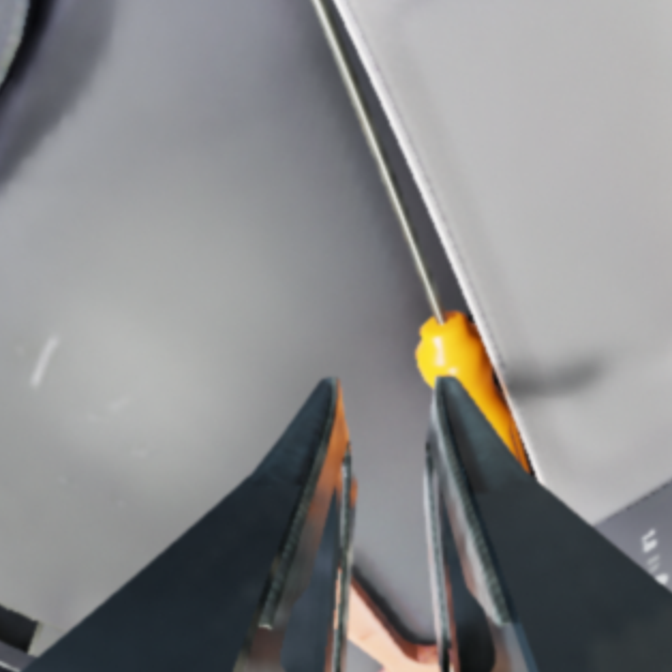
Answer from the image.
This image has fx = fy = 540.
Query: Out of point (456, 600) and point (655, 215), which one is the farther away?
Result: Point (655, 215)
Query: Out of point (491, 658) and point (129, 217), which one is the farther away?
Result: Point (129, 217)
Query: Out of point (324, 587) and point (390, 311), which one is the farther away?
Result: Point (390, 311)
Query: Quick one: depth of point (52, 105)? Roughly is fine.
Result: 4 inches
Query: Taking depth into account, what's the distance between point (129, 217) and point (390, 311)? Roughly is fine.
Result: 3 inches
